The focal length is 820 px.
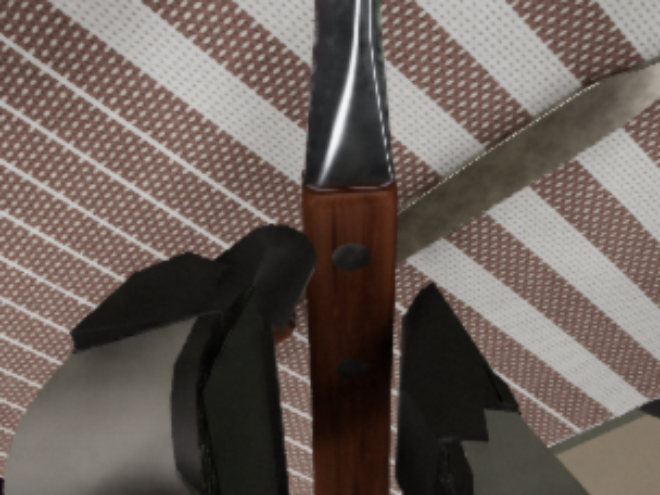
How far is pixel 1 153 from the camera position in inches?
6.58

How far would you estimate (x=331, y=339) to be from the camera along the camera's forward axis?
127 millimetres

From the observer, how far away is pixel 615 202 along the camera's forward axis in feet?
0.61

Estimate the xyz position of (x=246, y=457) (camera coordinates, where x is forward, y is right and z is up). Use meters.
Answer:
(0.101, -0.010, -0.026)

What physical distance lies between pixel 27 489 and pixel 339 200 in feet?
0.17

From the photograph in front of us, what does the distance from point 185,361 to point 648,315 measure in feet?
0.54

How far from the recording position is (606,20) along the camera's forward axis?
0.15 meters

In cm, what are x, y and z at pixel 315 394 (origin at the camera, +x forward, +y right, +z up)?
(13.7, -0.2, -2.5)

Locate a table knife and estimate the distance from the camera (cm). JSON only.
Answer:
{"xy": [585, 124], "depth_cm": 16.4}

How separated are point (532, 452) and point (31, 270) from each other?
0.437 ft

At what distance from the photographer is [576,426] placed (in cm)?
25.3

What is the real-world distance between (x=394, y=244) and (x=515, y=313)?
108 millimetres

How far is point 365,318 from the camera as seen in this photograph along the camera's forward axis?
123 millimetres

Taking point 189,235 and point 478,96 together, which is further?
point 189,235

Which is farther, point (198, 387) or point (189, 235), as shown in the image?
point (189, 235)

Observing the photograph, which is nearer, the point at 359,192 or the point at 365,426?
the point at 359,192

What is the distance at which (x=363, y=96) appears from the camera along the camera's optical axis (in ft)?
0.32

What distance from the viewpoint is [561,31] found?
153 mm
